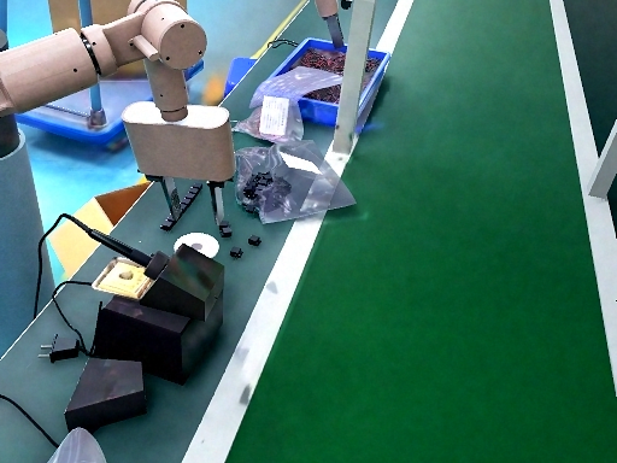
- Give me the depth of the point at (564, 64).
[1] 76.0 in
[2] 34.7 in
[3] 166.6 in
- [1] 76.0 in
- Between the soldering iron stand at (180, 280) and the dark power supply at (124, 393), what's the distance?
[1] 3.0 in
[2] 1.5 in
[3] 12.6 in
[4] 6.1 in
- [4] 6.1 in
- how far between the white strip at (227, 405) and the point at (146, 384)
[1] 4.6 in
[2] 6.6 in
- [1] 4.6 in
